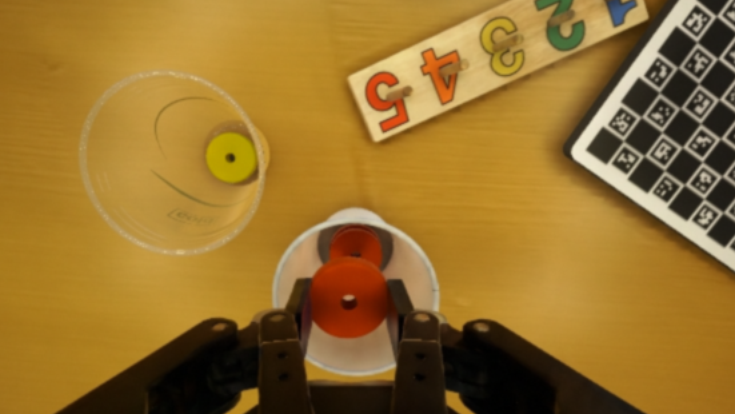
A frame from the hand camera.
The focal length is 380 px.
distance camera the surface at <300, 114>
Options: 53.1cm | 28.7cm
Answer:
28.7cm
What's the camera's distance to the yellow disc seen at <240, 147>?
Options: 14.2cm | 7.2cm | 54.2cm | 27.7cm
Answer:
27.7cm
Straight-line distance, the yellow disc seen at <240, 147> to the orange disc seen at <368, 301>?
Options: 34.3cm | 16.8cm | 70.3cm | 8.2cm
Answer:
16.8cm
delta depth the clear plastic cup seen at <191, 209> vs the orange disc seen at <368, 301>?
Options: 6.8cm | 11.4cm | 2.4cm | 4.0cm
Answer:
6.8cm
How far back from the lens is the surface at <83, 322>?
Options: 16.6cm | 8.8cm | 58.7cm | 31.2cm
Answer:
31.2cm
